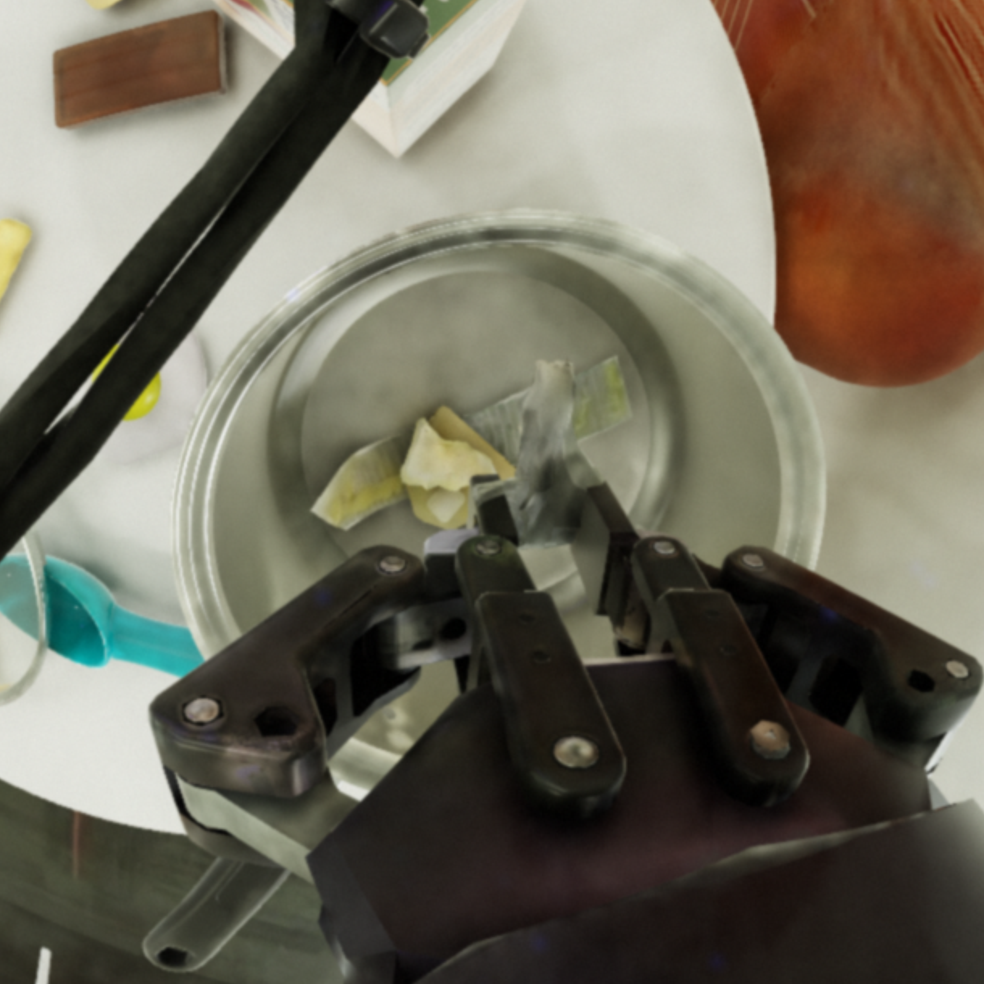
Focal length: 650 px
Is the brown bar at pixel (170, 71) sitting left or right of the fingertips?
Left.

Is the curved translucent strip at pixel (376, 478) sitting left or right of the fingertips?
Left.

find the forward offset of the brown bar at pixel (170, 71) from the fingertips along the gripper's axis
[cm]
7.6 centimeters.

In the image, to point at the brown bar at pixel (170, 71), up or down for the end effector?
Up.

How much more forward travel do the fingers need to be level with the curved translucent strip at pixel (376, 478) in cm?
7.5 centimeters.

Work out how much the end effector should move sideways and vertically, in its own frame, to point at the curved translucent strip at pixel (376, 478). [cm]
Left by 4.7 centimeters, down by 2.4 centimeters.

